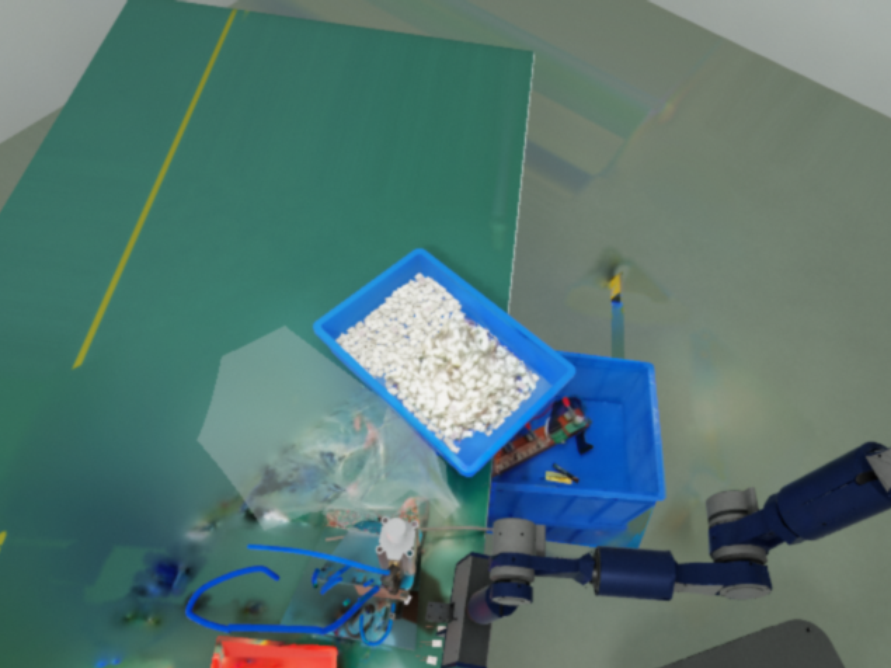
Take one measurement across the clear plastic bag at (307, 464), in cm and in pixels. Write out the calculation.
Physical size ≈ 29.3 cm
Edges: (255, 517), (377, 395)
Apparent size = sqrt((377 - 255)^2 + (517 - 395)^2) = 173 px
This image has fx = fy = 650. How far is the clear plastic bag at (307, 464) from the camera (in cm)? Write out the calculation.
Depth = focal length * physical size / apparent size = 650 * 29.3 / 173 = 110.1 cm
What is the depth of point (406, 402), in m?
1.242
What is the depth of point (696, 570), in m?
0.779
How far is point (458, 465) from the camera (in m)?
1.114
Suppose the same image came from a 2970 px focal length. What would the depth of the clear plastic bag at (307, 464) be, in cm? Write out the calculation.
Depth = focal length * physical size / apparent size = 2970 * 29.3 / 173 = 503.0 cm
